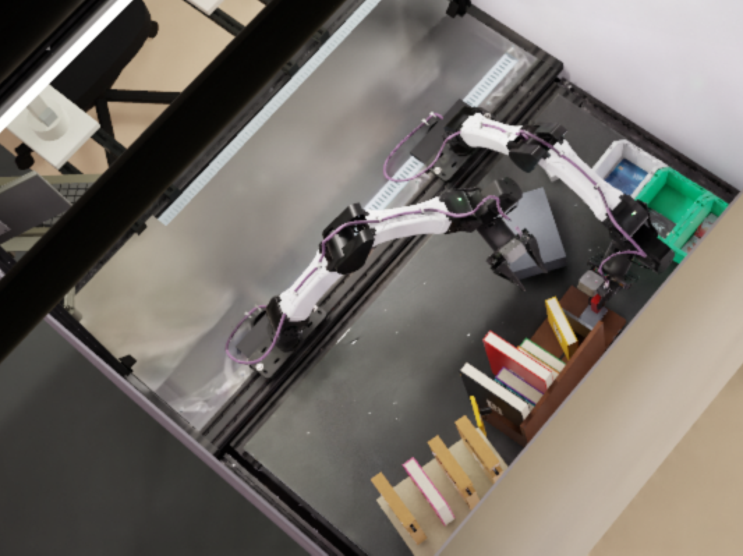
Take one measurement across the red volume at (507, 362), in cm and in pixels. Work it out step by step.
Physical size ≈ 15.6 cm
Endpoints: (485, 347), (547, 389)
Size in pixels = √((547 - 485)² + (389 - 347)²) = 75 px
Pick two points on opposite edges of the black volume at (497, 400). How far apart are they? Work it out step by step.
Physical size ≈ 15.9 cm
Endpoints: (461, 376), (524, 419)
Size in pixels = √((524 - 461)² + (419 - 376)²) = 76 px
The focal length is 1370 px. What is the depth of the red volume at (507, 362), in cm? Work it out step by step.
Depth = focal length · physical size / size in pixels = 1370 · 15.6 / 75 = 285.0 cm
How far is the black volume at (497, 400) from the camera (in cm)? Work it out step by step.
Depth = focal length · physical size / size in pixels = 1370 · 15.9 / 76 = 286.6 cm
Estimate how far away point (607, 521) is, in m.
2.85
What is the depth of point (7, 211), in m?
2.61
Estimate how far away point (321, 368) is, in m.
3.05
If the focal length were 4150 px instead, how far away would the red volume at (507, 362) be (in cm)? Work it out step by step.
Depth = focal length · physical size / size in pixels = 4150 · 15.6 / 75 = 863.2 cm
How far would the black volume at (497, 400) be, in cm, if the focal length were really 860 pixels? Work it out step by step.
Depth = focal length · physical size / size in pixels = 860 · 15.9 / 76 = 179.9 cm
